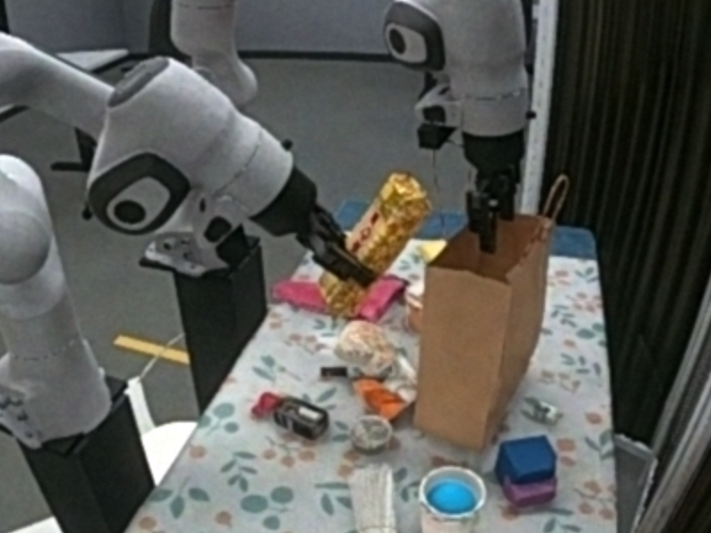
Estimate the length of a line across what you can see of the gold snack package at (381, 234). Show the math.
Real size ≈ 18.0 cm
Opposite edges: (327, 310), (418, 183)
Size in the image = √((418 - 327)² + (310 - 183)²) = 156 px
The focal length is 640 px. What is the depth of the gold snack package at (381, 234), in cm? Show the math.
Distance from the camera = focal length · real size / size in the image = 640 · 18.0 / 156 = 73.8 cm
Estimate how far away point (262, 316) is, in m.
1.420
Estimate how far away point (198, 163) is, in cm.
58.1
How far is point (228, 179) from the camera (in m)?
0.595
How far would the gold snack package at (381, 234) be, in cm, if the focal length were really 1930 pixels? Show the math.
Distance from the camera = focal length · real size / size in the image = 1930 · 18.0 / 156 = 222.7 cm
